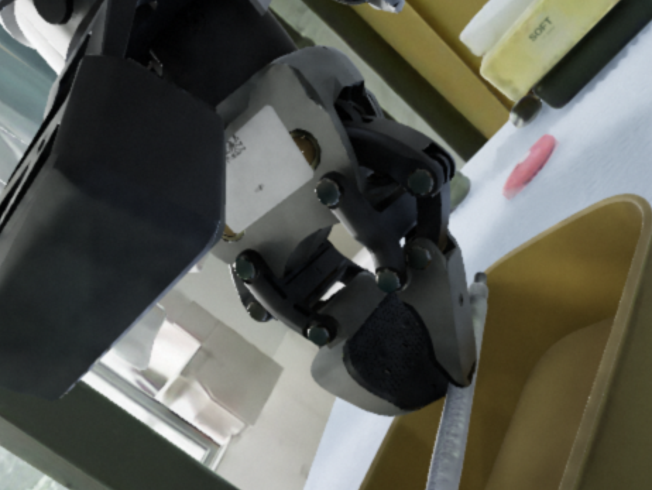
foreground pick, the spot at x=438, y=283 vs the pink oval disc at x=551, y=144:
The spot at x=438, y=283.
the yellow tissue box at x=521, y=51 distance to camera:
557 millimeters.
line length the spot at x=168, y=60 to the pen at x=448, y=470:
147 millimeters.
distance from camera to the pen at x=448, y=470:
182 millimeters.
camera-to-spot at x=168, y=60 distance:
190 millimeters.
the spot at x=136, y=17 depth (from camera):
178 millimeters.
